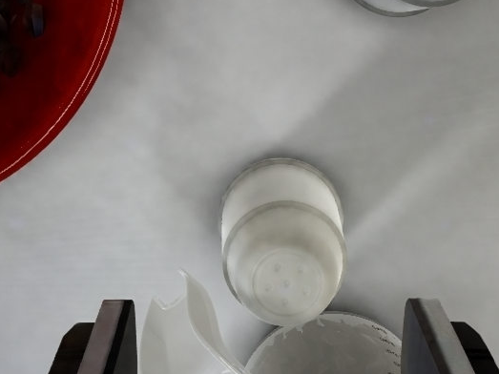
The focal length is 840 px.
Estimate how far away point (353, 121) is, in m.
0.296
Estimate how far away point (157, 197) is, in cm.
30.3
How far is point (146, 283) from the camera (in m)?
0.311
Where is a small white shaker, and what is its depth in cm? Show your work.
Position in the image: (269, 238)
Opposite edges: (222, 248), (343, 235)
Apparent span = √((343 − 222)² + (248 − 235)²) = 122 px
True span ≈ 3.6 cm
Depth = focal length × true span ÷ apparent span = 840 × 3.6 ÷ 122 = 24.8 cm
